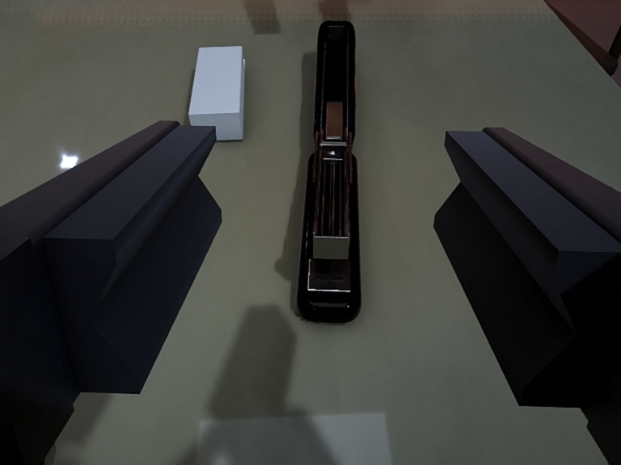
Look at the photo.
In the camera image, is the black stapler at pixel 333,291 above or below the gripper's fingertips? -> Below.
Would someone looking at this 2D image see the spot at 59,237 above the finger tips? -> No.
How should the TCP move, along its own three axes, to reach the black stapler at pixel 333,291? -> 0.1 in right, 3.0 in down, 3.0 in forward.
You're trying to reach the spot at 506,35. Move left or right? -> Right.
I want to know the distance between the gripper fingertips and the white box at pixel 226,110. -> 7.7 in.
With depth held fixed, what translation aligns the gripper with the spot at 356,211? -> 0.6 in right, 2.4 in down.
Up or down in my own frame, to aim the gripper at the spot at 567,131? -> Down.
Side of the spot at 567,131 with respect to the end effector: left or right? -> Right.
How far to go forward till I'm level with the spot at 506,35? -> 13.0 in.
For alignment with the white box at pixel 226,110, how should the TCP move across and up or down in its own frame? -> 2.3 in left, 0.9 in down.
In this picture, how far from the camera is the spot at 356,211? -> 9.6 in.
